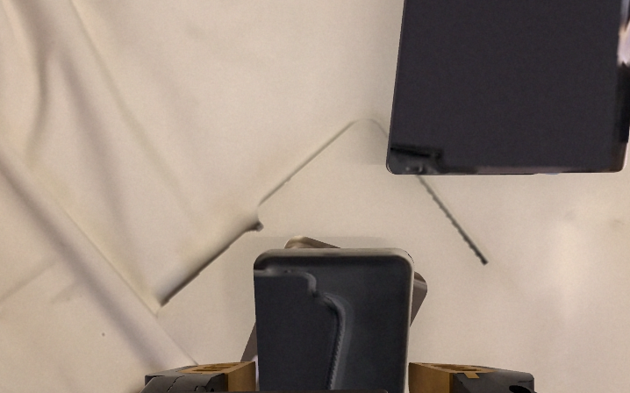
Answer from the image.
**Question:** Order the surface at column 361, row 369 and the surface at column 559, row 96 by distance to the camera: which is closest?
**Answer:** The surface at column 559, row 96.

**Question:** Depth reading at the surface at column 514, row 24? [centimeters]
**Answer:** ~13.3 cm.

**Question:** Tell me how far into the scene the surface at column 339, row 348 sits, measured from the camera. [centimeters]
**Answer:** ~16.4 cm.

